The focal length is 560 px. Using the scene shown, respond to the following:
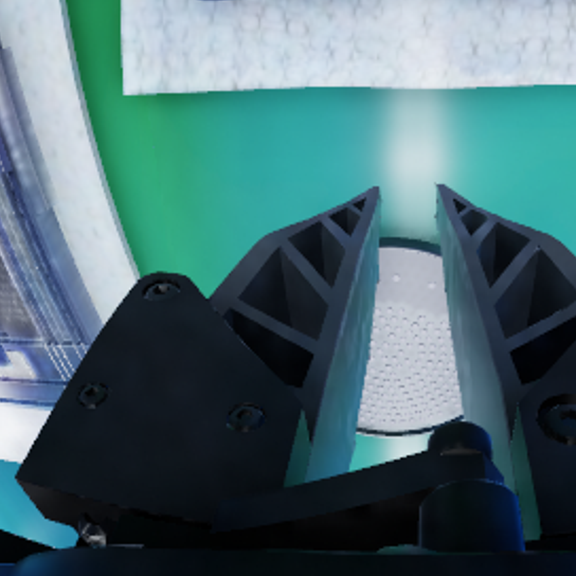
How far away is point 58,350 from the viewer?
25.5cm

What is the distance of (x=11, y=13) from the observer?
0.574 feet

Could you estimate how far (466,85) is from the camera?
0.512 feet

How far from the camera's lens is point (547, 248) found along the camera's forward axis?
0.250 feet

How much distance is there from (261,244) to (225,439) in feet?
0.138

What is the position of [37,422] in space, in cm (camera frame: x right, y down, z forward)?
(-14.8, 8.3, 30.8)

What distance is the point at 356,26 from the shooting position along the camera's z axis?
15.4 cm

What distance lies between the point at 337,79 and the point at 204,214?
2.88 inches

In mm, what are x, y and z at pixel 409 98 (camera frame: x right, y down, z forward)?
(38, -60, 168)

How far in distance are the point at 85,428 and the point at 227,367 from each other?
0.015 meters

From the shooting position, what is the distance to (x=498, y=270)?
0.094m

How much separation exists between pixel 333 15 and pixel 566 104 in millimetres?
81

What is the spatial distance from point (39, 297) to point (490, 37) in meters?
0.211

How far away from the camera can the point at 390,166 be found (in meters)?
0.183

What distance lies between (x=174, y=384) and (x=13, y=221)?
0.201 m

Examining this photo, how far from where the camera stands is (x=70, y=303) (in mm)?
229

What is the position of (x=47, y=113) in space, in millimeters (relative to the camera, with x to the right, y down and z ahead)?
(-93, -60, 194)

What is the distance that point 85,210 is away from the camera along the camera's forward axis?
0.215 metres
